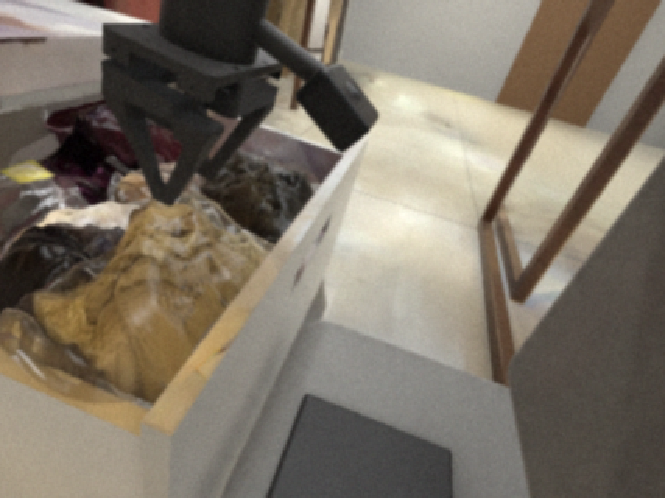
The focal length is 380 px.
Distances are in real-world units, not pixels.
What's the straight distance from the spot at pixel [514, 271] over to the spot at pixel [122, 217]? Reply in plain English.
They're about 94.5 centimeters apart.
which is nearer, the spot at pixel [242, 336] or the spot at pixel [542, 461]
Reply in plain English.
It's the spot at pixel [542, 461].
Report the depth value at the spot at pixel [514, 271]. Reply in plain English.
Close to 103.9 centimeters.
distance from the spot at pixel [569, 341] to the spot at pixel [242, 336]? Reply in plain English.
Roughly 19.3 centimeters.
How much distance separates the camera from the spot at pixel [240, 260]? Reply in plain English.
That's 34.7 centimeters.
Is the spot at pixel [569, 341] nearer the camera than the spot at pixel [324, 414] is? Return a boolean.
True
